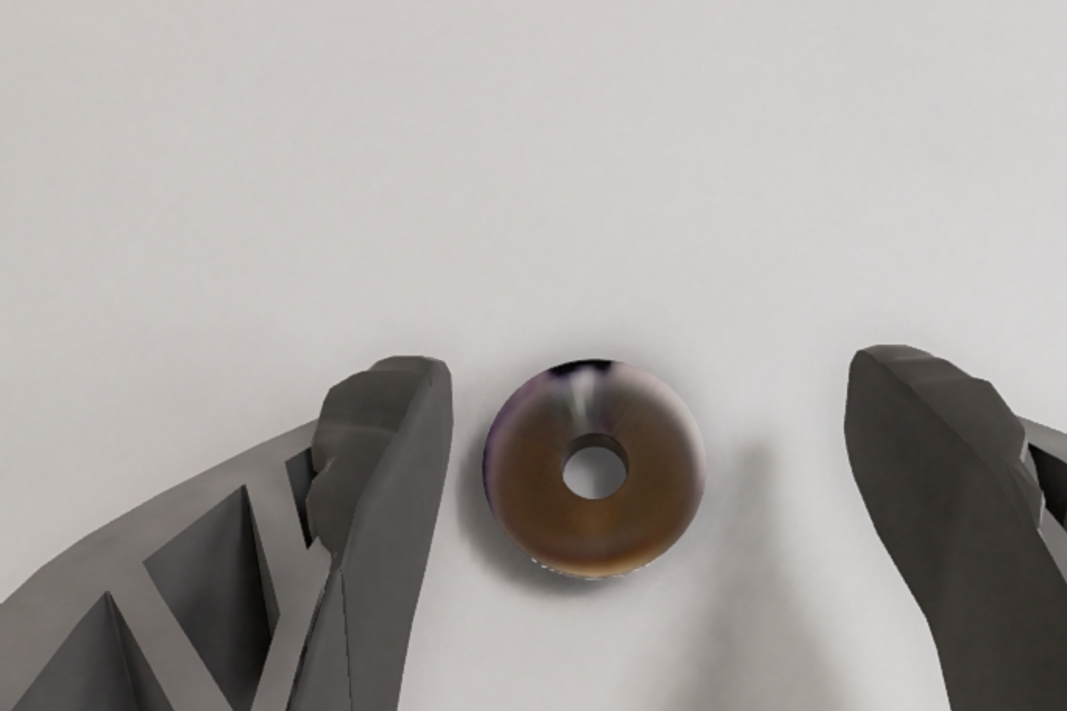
The breadth of the brown ring @ (652, 521) is about 0.8 inches.
